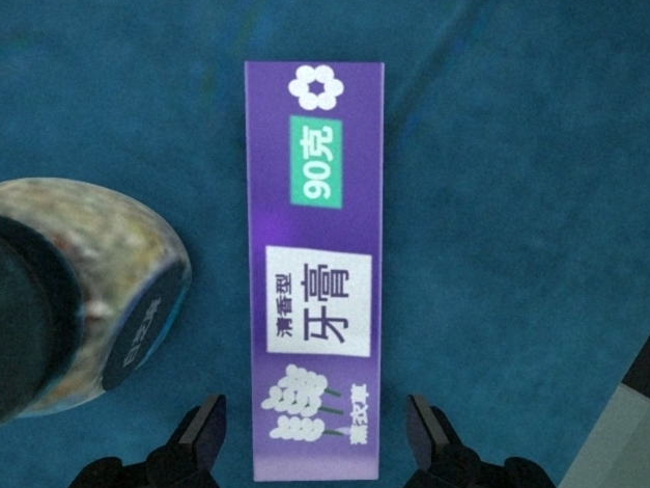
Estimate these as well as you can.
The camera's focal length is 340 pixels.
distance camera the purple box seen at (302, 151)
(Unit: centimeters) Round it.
Roughly 15 centimeters.
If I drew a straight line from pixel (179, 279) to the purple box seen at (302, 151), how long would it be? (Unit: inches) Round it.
About 3 inches apart.
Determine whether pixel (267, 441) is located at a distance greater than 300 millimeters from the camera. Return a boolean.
false
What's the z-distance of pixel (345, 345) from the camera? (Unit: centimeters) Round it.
About 15 centimeters from the camera.
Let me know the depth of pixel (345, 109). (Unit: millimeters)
Pixel (345, 109) sits about 144 millimeters away.
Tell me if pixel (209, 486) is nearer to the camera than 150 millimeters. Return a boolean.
true
